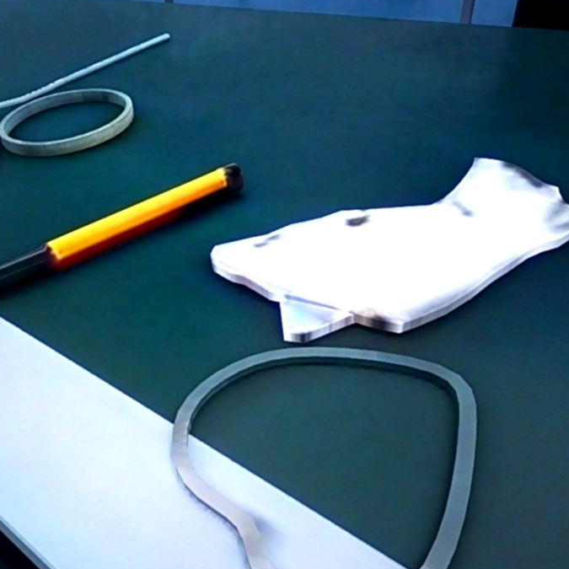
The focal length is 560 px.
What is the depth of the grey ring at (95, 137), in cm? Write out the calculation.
Actual size ≈ 7.7 cm
Edges: (1, 138), (132, 105)
Size in the image = √((132 - 1)² + (138 - 105)²) = 135 px
Distance from the camera = focal length · actual size / size in the image = 560 · 7.7 / 135 = 31.9 cm
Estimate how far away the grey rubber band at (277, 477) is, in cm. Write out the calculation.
Actual size ≈ 7.0 cm
Edges: (174, 463), (467, 503)
Size in the image = √((467 - 174)² + (503 - 463)²) = 296 px
Distance from the camera = focal length · actual size / size in the image = 560 · 7.0 / 296 = 13.2 cm
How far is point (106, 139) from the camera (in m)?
0.310
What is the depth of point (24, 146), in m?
0.304
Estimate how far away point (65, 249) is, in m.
0.216
